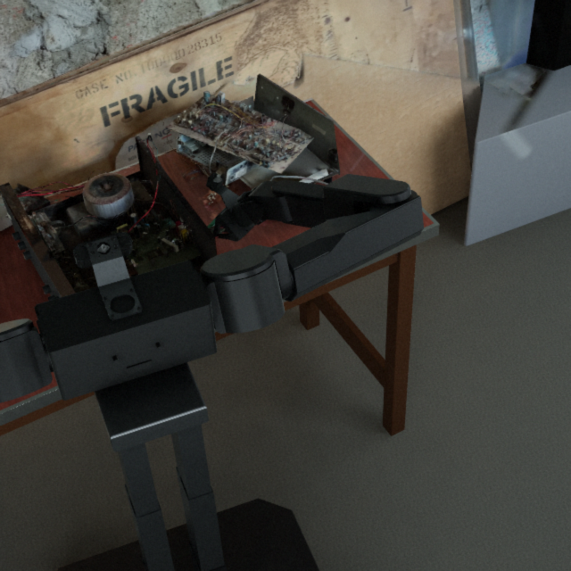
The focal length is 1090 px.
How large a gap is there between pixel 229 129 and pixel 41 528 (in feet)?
3.782

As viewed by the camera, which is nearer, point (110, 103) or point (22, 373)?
point (22, 373)

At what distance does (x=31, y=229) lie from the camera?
222.8cm

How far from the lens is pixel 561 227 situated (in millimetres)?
3525

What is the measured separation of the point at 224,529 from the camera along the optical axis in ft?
8.238

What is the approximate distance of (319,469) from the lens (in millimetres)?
2903

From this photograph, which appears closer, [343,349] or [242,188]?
[242,188]

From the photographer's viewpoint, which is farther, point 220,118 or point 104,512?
point 104,512

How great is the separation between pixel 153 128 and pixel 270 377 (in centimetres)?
82.1

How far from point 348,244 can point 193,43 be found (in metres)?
1.028

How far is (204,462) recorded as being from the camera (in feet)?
5.959

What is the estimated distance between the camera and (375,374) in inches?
115.74

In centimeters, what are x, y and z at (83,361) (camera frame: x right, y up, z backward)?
(-31.2, -11.8, -167.5)

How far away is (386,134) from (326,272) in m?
1.493

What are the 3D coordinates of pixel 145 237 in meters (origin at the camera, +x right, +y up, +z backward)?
(-0.304, 0.104, -2.363)

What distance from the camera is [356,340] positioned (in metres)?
2.967

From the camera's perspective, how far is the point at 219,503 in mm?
2840
